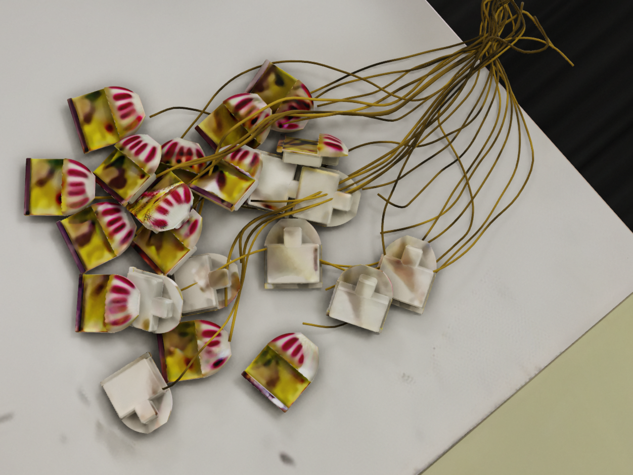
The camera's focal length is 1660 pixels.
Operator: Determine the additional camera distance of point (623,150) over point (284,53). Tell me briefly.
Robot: Estimated 756 millimetres.
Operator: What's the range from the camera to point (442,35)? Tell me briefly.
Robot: Its depth is about 1030 millimetres.
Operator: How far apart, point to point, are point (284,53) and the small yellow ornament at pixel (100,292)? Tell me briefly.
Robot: roughly 186 millimetres
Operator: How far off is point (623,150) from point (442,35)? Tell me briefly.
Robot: Best guess: 794 millimetres.
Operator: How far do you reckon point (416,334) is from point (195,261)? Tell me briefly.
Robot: About 141 millimetres.
